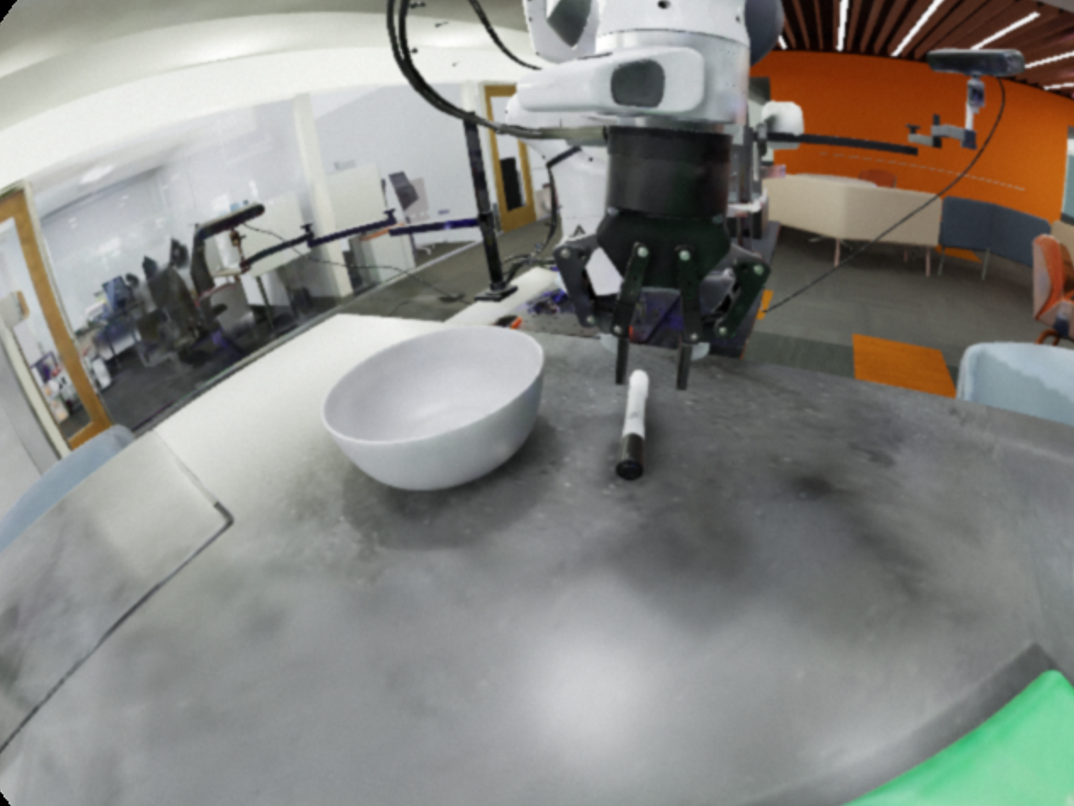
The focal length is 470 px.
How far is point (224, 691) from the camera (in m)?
0.186
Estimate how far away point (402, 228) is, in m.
1.049
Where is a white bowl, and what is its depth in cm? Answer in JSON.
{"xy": [482, 396], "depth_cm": 40.8}
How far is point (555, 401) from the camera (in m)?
0.414
